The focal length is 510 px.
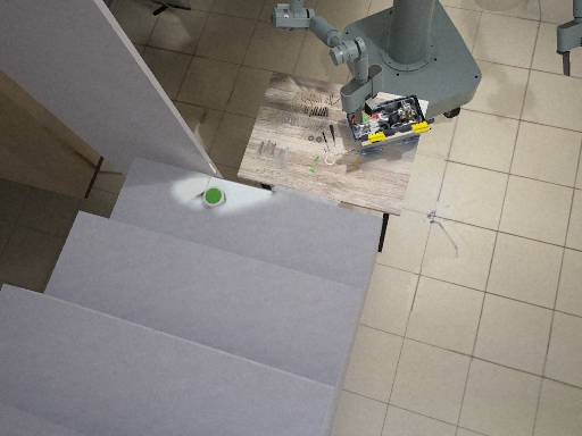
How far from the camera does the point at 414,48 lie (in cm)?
222.4

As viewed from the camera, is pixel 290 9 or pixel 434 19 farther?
pixel 434 19

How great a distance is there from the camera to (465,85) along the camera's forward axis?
227.4 centimetres

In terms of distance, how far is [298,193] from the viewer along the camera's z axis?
5.797ft

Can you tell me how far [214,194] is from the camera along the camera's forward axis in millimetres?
1703

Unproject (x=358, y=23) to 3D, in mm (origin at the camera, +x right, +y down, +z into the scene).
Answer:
(326, -938, 2439)

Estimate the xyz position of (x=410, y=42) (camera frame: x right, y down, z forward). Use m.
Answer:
(0.517, -0.757, 2.185)

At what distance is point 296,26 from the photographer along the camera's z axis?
1658mm

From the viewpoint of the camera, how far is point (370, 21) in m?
2.44

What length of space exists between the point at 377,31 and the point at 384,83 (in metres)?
0.29

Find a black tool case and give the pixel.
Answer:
(374, 137)

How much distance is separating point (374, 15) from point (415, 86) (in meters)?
0.44

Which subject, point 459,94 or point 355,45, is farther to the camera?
point 459,94

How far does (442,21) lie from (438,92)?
382 mm

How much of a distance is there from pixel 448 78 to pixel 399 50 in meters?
0.26

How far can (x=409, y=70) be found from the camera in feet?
7.62

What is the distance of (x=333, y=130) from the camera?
1.83 meters

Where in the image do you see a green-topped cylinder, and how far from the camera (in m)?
[217,195], 1.701 m

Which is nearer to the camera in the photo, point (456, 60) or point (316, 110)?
point (316, 110)
